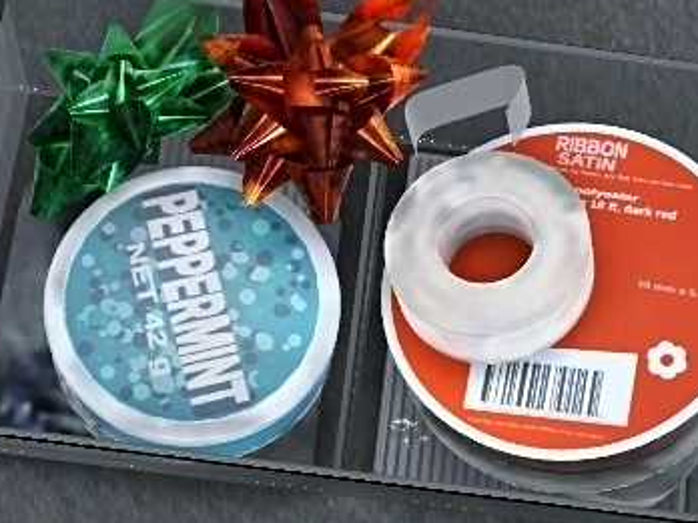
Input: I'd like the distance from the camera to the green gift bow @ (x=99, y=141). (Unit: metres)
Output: 0.397 metres or so.
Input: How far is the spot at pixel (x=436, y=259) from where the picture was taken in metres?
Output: 0.386 metres, roughly.
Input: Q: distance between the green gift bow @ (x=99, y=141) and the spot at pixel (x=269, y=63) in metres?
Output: Roughly 0.050 metres in a straight line.
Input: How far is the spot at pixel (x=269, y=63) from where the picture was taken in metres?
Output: 0.388 metres from the camera.
